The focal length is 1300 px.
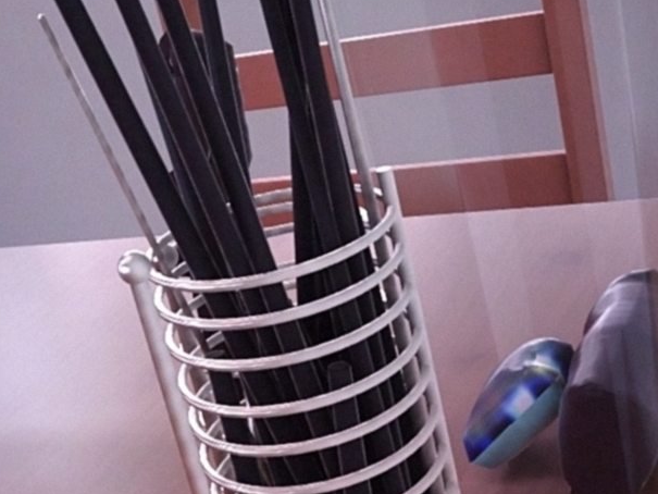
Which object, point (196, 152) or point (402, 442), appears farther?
point (402, 442)

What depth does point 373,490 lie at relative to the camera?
338 mm

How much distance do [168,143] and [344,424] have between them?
0.091 metres

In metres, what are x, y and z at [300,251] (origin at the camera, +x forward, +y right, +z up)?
(0.324, -0.007, -0.001)

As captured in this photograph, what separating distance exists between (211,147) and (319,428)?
3.14 inches

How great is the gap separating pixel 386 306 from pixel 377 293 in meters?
0.022

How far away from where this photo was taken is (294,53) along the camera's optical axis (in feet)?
0.977

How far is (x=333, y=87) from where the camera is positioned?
1260mm

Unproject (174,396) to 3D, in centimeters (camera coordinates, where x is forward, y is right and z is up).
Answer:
(30.8, -3.7, -3.6)

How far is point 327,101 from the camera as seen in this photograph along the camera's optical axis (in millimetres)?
292

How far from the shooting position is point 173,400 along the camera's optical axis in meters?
0.308

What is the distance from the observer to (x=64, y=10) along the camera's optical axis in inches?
10.77

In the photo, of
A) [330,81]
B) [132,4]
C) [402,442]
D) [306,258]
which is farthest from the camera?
[330,81]

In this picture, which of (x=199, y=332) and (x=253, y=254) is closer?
(x=253, y=254)

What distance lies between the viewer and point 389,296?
1.138 feet

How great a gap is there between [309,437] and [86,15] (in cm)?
12.9

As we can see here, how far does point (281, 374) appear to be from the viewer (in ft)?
1.075

